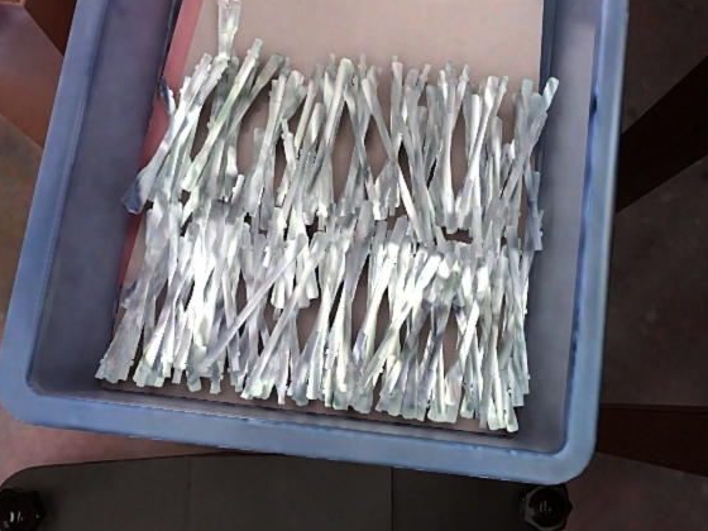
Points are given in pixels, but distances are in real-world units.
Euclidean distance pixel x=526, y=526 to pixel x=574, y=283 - 55 cm
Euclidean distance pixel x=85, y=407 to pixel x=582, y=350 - 23 cm
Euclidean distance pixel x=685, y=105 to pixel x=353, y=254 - 34 cm
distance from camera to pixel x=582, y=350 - 26 cm
